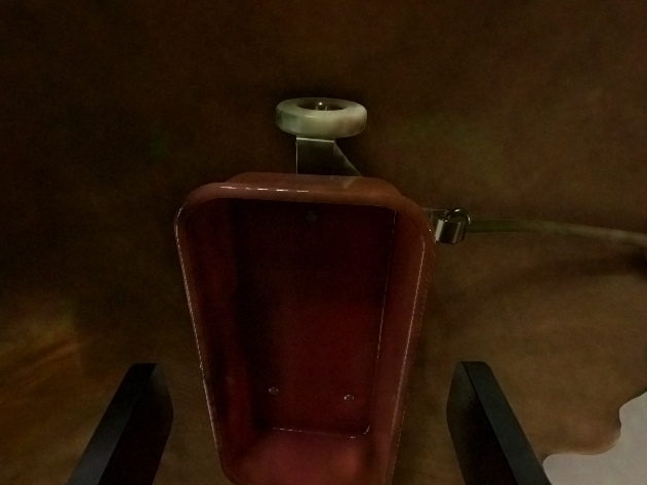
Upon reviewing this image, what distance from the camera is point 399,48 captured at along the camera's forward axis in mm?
89

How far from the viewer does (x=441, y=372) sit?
136mm

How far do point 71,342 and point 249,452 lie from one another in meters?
0.069

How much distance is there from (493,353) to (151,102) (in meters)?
0.124

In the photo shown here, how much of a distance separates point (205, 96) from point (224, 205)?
2.9 cm

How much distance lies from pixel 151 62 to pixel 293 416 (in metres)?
0.113

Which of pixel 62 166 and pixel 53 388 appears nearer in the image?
pixel 62 166

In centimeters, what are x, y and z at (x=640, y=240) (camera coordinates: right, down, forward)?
(7.1, -0.1, 8.8)

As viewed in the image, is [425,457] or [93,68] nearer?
[93,68]

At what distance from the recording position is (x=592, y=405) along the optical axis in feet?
0.373

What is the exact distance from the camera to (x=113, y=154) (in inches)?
3.80

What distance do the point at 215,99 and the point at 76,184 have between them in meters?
0.043

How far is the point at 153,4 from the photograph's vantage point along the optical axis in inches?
2.98

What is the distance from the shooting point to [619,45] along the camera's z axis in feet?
0.247

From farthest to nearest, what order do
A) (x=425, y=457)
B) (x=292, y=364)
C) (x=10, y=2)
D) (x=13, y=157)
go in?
1. (x=425, y=457)
2. (x=292, y=364)
3. (x=13, y=157)
4. (x=10, y=2)

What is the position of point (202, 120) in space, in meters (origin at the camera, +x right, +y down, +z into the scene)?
(-0.032, -0.032, 0.098)

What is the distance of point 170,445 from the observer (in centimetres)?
16.1

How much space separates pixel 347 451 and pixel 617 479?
0.172 m

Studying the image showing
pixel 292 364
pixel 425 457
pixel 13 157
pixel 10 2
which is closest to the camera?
pixel 10 2

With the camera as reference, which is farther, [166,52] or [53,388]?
[53,388]

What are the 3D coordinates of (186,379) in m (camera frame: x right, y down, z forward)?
(-0.056, 0.056, 0.155)

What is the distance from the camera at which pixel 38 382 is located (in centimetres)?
12.8

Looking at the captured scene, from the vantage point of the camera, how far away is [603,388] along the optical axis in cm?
11.1
